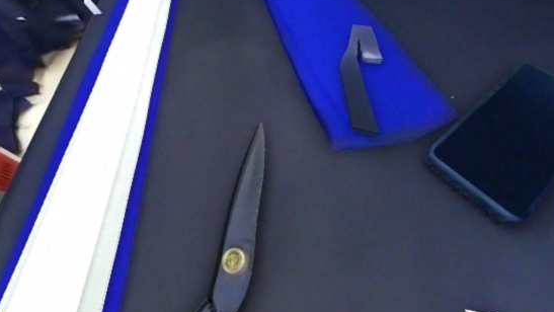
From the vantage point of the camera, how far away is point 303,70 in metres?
0.238

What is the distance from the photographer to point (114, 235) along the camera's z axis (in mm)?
183

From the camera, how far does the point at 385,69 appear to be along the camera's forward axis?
0.228m

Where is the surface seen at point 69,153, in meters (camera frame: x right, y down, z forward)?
(-0.193, -0.003, 0.224)

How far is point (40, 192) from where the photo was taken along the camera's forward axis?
8.26 inches

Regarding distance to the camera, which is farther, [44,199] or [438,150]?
[44,199]

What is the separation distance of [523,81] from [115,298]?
1.273ft

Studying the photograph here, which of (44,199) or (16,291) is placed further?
(44,199)

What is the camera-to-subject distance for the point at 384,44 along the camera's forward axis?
0.805 ft

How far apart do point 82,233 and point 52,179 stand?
0.071 m

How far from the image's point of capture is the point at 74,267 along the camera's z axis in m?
0.173

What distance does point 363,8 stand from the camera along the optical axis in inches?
10.93

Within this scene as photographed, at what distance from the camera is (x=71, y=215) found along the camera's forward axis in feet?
0.631

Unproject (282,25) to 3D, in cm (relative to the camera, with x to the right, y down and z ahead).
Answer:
(0.9, -16.1, 27.5)

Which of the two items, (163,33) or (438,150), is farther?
(163,33)

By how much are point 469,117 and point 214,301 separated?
251 millimetres

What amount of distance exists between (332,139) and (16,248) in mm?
268

